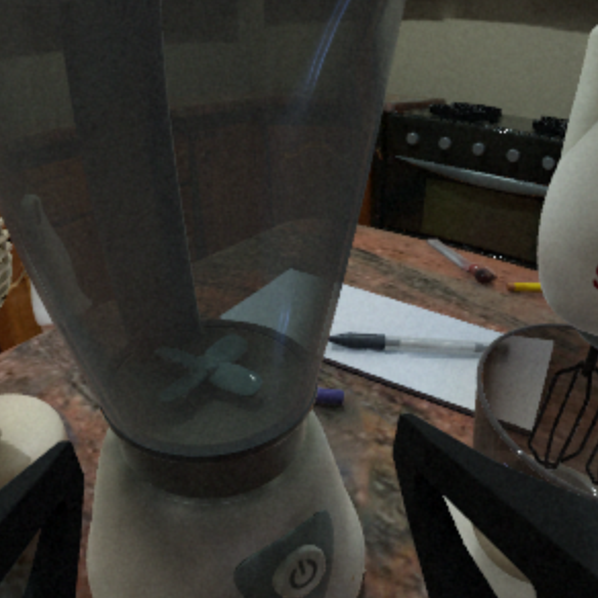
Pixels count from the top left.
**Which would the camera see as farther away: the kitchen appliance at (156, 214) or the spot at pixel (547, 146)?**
spot at pixel (547, 146)

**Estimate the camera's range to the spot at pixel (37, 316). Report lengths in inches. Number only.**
47.4

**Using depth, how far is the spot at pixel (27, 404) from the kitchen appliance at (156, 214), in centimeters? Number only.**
20.1

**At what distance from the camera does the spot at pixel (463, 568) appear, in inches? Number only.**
3.5

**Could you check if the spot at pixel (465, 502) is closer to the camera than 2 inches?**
No

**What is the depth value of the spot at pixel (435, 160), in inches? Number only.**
57.3

